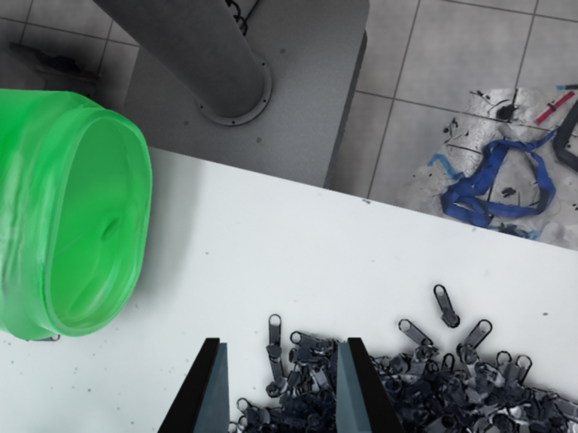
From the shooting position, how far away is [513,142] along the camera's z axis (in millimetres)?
1273

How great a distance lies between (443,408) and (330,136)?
28.30 inches

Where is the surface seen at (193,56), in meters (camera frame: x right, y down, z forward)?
(-0.153, -0.258, 0.663)

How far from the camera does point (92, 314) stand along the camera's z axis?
1.095 ft

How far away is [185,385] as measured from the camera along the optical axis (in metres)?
0.104

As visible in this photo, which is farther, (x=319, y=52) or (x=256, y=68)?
(x=319, y=52)

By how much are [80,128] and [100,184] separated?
0.123 metres

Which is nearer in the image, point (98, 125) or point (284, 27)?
point (98, 125)

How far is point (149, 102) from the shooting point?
40.17 inches

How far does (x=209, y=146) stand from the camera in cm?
98.8

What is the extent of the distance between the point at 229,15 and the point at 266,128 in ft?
1.009

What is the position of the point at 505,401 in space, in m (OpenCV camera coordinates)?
(0.159, 0.136, 0.302)

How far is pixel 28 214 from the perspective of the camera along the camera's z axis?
0.843 feet

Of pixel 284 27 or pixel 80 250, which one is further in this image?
pixel 284 27

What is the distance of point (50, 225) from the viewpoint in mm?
254

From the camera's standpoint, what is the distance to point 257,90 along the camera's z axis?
92.3cm

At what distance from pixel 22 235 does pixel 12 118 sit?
76mm
